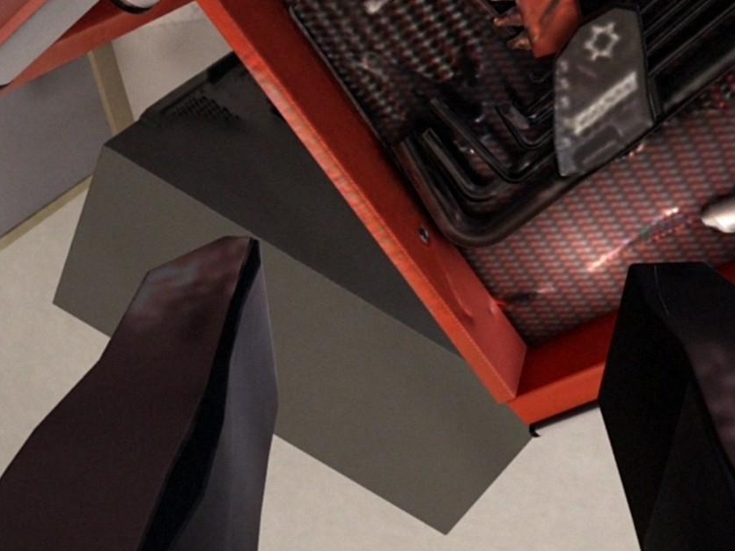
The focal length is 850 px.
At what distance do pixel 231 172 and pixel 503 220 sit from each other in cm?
52.9

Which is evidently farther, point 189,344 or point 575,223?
point 575,223

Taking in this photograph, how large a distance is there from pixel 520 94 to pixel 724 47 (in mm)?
63

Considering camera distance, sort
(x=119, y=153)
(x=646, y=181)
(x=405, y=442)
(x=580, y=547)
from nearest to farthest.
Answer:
(x=646, y=181) < (x=119, y=153) < (x=405, y=442) < (x=580, y=547)

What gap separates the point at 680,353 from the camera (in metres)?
0.076

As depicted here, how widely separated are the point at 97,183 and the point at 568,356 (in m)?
0.562

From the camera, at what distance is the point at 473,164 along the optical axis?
0.288 meters

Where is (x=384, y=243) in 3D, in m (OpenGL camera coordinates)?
(0.006, 0.011, -0.278)

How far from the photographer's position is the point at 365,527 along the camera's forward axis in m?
1.605

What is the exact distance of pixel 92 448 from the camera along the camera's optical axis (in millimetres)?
68

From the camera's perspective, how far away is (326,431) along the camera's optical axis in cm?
82.3

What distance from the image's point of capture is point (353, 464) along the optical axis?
834mm

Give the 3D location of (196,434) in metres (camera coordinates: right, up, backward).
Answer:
(-0.014, -0.013, -0.069)

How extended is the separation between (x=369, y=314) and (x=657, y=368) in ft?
2.149

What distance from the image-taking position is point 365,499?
1566 millimetres

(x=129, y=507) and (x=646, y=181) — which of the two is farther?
(x=646, y=181)

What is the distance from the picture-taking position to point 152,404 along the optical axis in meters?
0.072
